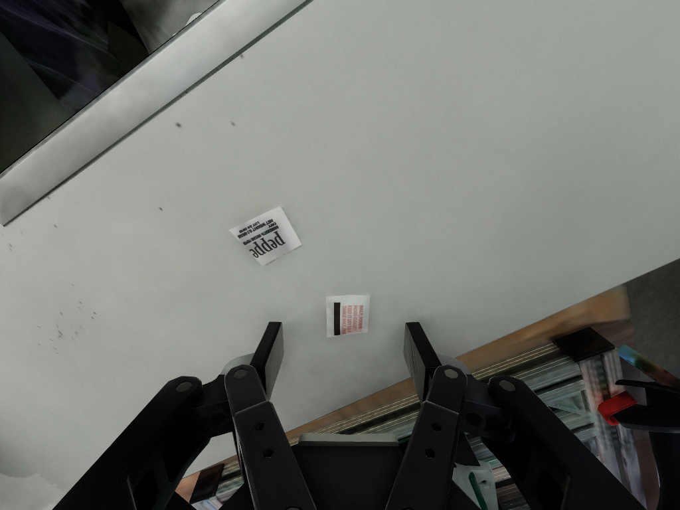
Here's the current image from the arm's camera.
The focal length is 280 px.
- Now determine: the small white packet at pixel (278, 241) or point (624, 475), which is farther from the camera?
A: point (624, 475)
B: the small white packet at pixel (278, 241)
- A
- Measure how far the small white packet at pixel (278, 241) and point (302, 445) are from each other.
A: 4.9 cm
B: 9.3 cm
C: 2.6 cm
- B
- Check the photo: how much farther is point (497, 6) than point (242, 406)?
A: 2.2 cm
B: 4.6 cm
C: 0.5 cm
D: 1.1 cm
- A
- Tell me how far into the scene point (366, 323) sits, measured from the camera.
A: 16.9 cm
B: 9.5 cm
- A
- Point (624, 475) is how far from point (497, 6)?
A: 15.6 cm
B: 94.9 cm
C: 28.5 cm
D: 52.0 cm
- D
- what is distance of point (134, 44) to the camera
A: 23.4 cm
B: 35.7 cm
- B
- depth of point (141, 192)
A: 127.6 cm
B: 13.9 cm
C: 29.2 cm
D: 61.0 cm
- B
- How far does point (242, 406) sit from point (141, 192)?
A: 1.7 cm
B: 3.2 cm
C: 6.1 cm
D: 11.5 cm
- D
